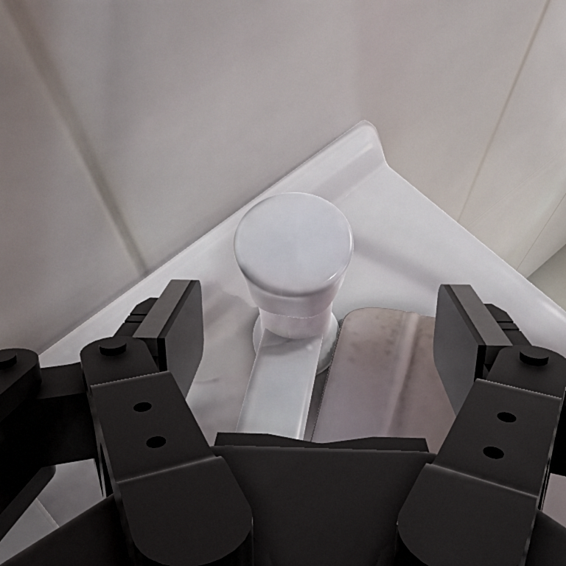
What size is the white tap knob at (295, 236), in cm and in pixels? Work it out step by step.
True size ≈ 4.3 cm
Edges: (270, 313), (310, 194)
Size in the image = √((310 - 270)² + (313 - 194)²) = 126 px
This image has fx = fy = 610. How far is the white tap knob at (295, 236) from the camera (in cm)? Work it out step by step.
Depth = focal length · true size / size in the image = 610 · 4.3 / 126 = 20.8 cm
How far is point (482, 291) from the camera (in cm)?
27.9
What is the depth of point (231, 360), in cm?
27.3
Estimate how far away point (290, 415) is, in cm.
21.5
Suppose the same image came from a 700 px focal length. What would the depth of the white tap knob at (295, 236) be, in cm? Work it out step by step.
Depth = focal length · true size / size in the image = 700 · 4.3 / 126 = 23.9 cm
